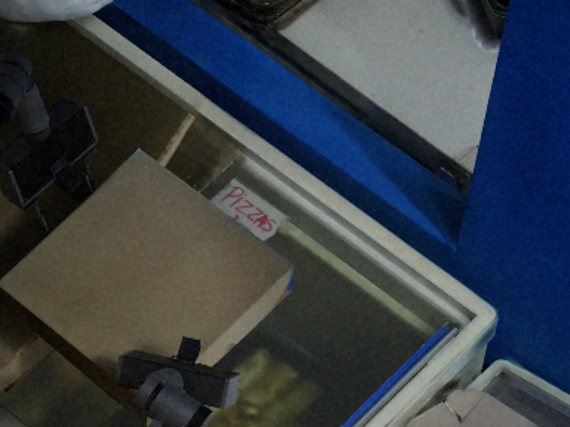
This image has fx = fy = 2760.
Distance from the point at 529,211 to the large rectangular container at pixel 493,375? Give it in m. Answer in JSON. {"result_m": 0.3}
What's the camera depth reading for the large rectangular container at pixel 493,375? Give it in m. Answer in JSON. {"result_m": 4.3}
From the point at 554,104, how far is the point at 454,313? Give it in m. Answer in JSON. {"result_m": 0.5}
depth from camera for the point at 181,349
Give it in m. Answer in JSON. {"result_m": 3.9}
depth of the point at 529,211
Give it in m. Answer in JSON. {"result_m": 4.1}
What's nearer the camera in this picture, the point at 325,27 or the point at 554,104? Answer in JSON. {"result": "point at 554,104"}
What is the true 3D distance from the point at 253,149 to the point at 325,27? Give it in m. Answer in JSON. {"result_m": 0.3}
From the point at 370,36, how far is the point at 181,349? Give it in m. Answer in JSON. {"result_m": 0.9}
